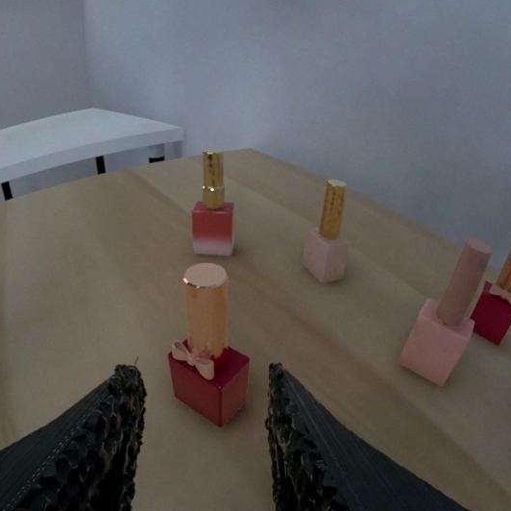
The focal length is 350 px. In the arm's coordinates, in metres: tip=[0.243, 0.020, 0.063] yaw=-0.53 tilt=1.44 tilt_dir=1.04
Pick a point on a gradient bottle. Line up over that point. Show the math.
Gradient bottle: pixel (212, 237)
Spot straight below the gripper: (210, 479)
Offset right in the image ≈ -0.004 m
Offset up in the image ≈ 0.184 m
Image right, in the arm's axes = (cos(yaw), sin(yaw)) = (cos(-0.53), sin(-0.53)) = (0.863, -0.506)
Image up, in the arm's axes = (-sin(yaw), cos(yaw)) = (0.506, 0.863)
Move = offset right × image right + offset up × image up = -0.004 × (0.863, -0.506) + 0.184 × (0.506, 0.863) = (0.090, 0.161) m
Target = tip + move = (0.243, 0.020) + (0.090, 0.161) = (0.333, 0.181) m
Distance to move = √(0.090² + 0.161²) = 0.184 m
Lined up before the move (within 0.02 m)? 0.184 ≥ 0.02, so no
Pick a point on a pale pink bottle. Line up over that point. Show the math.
Pale pink bottle: pixel (324, 261)
Spot straight below the gripper: (210, 479)
Offset right in the image ≈ 0.078 m
Offset up in the image ≈ 0.146 m
Image right, in the arm's axes = (cos(yaw), sin(yaw)) = (cos(-0.53), sin(-0.53)) = (0.863, -0.506)
Image up, in the arm's axes = (-sin(yaw), cos(yaw)) = (0.506, 0.863)
Move = offset right × image right + offset up × image up = 0.078 × (0.863, -0.506) + 0.146 × (0.506, 0.863) = (0.141, 0.087) m
Target = tip + move = (0.243, 0.020) + (0.141, 0.087) = (0.384, 0.107) m
Distance to move = √(0.141² + 0.087²) = 0.166 m
Lined up before the move (within 0.02 m)? 0.166 ≥ 0.02, so no
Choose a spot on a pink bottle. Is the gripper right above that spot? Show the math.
Pink bottle: pixel (433, 338)
Spot straight below the gripper: (210, 479)
Offset right in the image ≈ 0.118 m
Offset up in the image ≈ 0.055 m
Image right, in the arm's axes = (cos(yaw), sin(yaw)) = (cos(-0.53), sin(-0.53)) = (0.863, -0.506)
Image up, in the arm's axes = (-sin(yaw), cos(yaw)) = (0.506, 0.863)
Move = offset right × image right + offset up × image up = 0.118 × (0.863, -0.506) + 0.055 × (0.506, 0.863) = (0.130, -0.012) m
Target = tip + move = (0.243, 0.020) + (0.130, -0.012) = (0.373, 0.008) m
Distance to move = √(0.130² + (-0.012)²) = 0.131 m
Lined up (within 0.02 m)? 0.131 ≥ 0.02, so no
